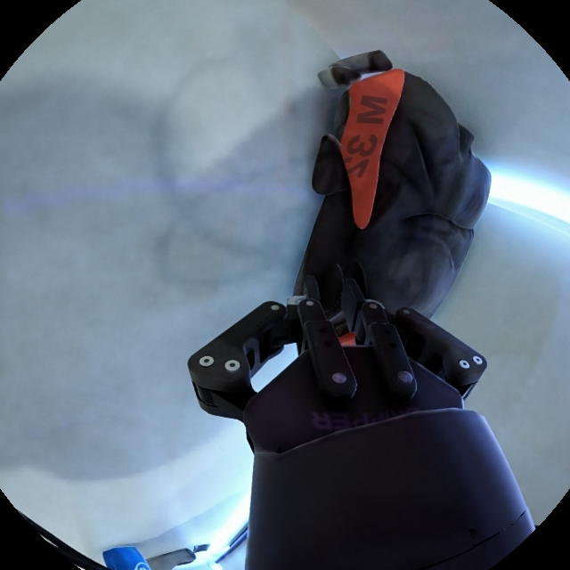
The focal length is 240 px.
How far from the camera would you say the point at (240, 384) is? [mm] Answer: 79 millimetres from the camera.
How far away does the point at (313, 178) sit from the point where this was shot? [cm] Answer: I'd estimate 15.3 centimetres.
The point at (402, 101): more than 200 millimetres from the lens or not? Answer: No.
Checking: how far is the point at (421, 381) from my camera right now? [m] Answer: I'd estimate 0.078 metres.
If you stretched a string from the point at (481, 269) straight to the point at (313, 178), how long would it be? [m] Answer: About 0.201 metres apart.
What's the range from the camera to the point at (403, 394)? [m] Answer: It's 0.068 metres away.
